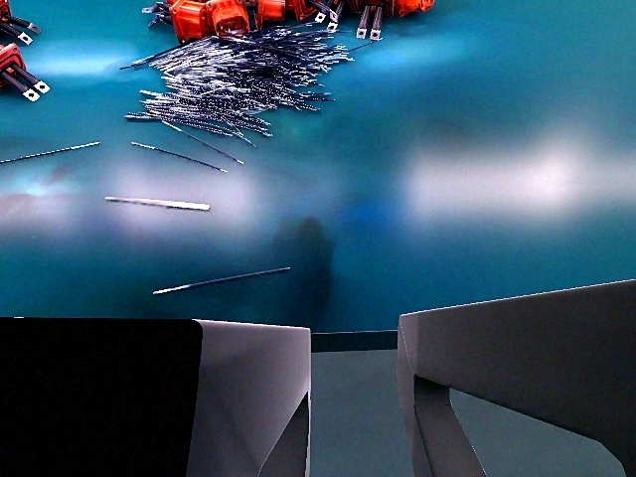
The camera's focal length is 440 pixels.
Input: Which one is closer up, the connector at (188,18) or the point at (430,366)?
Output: the point at (430,366)
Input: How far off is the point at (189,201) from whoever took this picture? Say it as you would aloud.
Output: thirty-five centimetres
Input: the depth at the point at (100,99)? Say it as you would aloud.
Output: forty-two centimetres
